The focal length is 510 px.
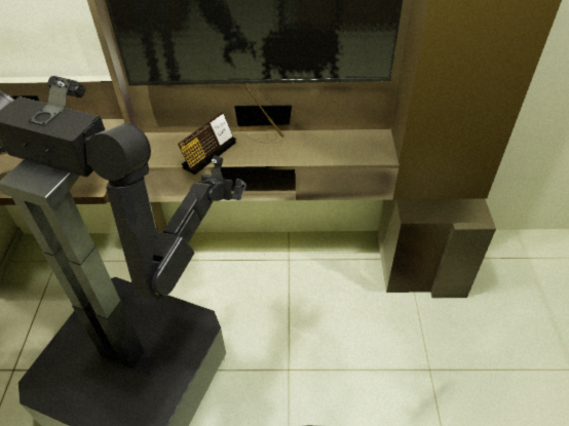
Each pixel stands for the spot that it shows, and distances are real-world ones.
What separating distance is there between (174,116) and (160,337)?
908mm

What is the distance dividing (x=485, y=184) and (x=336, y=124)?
0.661 m

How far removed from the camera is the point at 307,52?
5.952 feet

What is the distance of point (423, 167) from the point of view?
206.1 cm

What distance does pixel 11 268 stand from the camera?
2.597 metres

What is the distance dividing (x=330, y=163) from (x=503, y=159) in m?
0.875

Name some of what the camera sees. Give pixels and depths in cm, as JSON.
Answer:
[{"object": "desk calendar", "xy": [222, 139], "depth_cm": 210.7}]

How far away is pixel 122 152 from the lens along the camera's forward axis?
48.12 inches

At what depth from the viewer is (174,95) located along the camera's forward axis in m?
2.086

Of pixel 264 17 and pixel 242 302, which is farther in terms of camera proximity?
pixel 242 302

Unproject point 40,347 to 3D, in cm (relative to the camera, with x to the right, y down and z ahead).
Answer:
(-109.2, 60.2, 228.5)

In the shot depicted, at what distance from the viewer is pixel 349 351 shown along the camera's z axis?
88.29 inches

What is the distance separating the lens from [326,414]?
2055mm

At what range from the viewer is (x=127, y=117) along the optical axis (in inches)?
81.69

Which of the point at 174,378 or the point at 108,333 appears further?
the point at 174,378

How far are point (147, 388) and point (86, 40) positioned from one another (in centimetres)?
132.3

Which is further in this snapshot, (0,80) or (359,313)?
(359,313)

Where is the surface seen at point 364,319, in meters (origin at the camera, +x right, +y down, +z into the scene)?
(0.364, 0.489, 2.351)
